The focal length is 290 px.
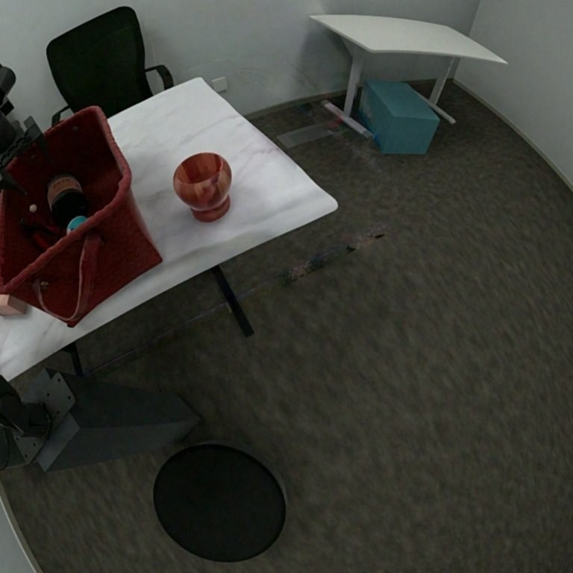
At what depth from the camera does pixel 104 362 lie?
42.43 inches

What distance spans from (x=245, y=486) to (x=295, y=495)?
0.286m

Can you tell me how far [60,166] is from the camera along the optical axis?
463 millimetres

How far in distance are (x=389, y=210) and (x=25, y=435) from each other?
1600 millimetres

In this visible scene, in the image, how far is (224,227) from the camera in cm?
48.3

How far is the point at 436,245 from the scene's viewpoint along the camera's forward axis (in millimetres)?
1304

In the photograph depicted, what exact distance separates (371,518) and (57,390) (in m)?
1.131

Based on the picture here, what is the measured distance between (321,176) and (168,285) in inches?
48.88

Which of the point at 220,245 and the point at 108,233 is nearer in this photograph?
the point at 108,233

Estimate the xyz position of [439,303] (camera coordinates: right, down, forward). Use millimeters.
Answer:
(699, 77, 1181)

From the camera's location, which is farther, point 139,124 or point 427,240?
point 427,240

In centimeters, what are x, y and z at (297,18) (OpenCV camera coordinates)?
(6.4, -158.8, 116.4)

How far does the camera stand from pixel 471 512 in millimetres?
785

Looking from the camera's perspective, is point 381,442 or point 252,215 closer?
point 252,215

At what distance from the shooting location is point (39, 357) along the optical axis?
0.406 meters

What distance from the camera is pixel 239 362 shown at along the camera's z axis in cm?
109.1

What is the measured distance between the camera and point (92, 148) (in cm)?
49.0
